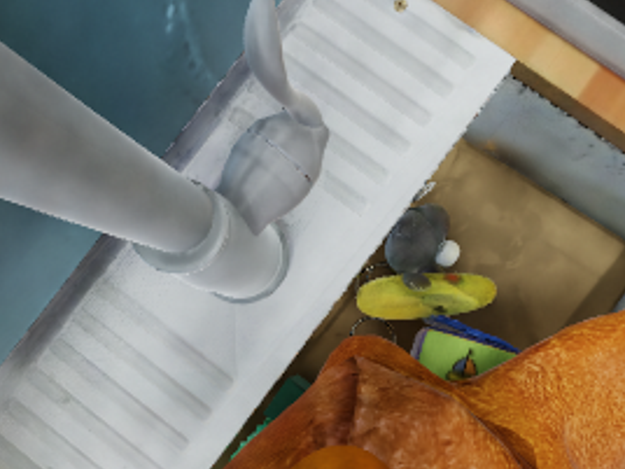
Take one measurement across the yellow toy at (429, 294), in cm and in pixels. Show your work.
True size ≈ 8.6 cm
Endpoints: (357, 300), (496, 290)
Size in the image = √((496 - 357)² + (300 - 290)²) = 139 px
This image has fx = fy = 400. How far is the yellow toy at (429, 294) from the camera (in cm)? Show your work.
Depth = focal length × true size / size in the image = 400 × 8.6 / 139 = 24.7 cm
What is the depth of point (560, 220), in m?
0.28
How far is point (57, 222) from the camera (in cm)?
12.6
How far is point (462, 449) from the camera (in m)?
0.16
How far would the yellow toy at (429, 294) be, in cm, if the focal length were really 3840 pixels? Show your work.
Depth = focal length × true size / size in the image = 3840 × 8.6 / 139 = 237.6 cm
